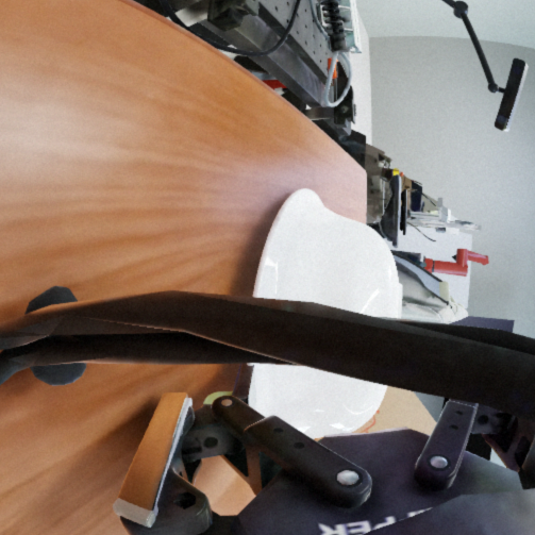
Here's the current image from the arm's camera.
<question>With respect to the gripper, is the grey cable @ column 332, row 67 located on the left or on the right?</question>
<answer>right</answer>
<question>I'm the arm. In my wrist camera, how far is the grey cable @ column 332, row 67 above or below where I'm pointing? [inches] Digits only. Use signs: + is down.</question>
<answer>-10.0</answer>
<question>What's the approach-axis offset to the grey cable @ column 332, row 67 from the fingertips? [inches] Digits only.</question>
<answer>6.3</answer>
